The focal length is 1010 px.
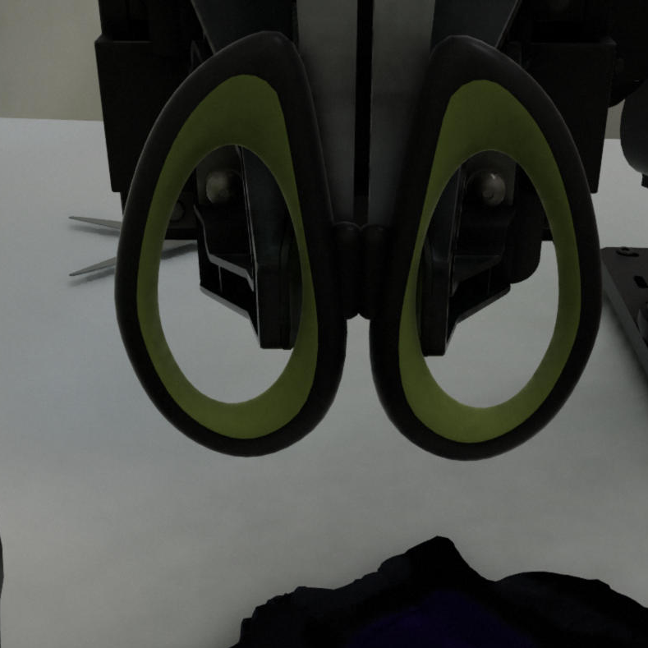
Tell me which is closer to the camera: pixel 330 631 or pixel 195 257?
pixel 330 631

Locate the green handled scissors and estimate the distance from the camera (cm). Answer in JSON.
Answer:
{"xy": [417, 94], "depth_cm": 12.9}

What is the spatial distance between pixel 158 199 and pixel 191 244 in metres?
0.466

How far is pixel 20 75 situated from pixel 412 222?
1055 mm

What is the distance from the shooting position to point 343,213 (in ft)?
0.440

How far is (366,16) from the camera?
191mm

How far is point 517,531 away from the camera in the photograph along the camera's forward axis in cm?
36.9

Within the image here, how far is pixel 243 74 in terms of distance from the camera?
12.6 centimetres

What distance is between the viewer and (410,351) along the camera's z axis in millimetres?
133

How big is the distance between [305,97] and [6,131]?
0.687m

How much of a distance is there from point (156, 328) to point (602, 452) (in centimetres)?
31.5

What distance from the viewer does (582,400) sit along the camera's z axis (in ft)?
1.476

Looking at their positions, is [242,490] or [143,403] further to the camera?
[143,403]

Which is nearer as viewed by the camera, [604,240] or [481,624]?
[481,624]

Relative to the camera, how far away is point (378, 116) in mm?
130

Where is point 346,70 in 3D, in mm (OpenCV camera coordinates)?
(3, -32, 130)

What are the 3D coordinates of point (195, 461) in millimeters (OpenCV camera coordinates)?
(-51, 55, 404)

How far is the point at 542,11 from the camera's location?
7.97 inches
